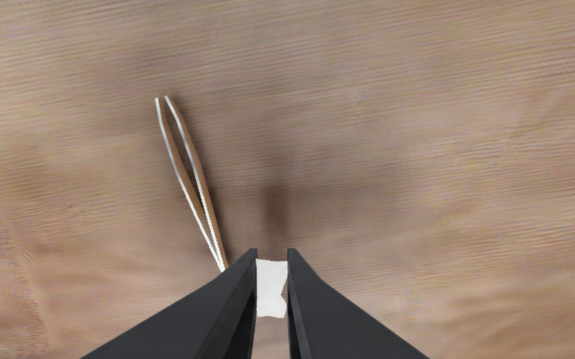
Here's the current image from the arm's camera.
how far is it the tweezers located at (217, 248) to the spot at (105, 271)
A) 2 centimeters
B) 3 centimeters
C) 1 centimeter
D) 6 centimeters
D
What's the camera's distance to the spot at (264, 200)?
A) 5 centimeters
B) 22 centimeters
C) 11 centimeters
C
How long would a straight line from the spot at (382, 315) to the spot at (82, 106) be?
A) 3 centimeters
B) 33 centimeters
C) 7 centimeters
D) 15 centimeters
D
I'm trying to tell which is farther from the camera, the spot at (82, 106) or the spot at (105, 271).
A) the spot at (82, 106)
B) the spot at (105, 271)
B
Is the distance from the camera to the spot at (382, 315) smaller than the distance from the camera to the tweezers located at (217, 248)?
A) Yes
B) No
B
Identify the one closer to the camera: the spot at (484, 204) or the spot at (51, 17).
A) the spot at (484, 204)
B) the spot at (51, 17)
B
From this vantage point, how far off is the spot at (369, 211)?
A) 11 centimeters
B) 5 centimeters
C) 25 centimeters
A
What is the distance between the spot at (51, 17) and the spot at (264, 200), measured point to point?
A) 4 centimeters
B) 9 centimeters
B
